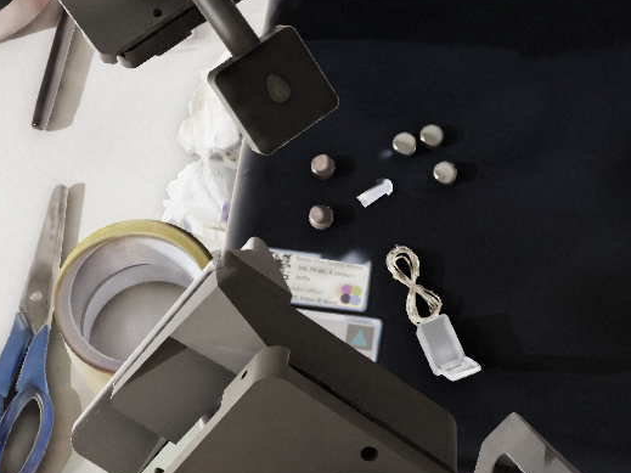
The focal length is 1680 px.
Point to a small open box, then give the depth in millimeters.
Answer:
(433, 344), 793 millimeters

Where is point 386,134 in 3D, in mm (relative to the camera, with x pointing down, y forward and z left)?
(-51, 835, -35)

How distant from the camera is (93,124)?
1020 millimetres

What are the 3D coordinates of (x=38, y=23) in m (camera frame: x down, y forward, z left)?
(-0.133, 1.045, 0.173)

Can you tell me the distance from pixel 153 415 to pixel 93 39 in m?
0.363

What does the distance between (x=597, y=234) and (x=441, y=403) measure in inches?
4.57

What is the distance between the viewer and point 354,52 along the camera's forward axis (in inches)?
33.54

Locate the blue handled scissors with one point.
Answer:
(34, 376)

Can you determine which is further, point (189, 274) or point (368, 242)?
point (189, 274)

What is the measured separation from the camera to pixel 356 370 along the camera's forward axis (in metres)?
0.387

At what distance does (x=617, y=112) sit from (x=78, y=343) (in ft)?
1.003

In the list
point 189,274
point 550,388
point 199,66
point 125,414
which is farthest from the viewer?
point 199,66

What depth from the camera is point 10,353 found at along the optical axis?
95.5cm

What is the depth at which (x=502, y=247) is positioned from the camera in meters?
0.814

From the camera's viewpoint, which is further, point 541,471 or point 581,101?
point 581,101

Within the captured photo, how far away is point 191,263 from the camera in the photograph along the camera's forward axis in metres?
0.923

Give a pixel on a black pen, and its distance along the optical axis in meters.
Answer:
[61,41], 1.028 meters

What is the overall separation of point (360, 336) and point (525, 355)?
3.10 inches

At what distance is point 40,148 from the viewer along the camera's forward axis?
3.325 ft

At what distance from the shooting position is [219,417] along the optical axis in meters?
0.370
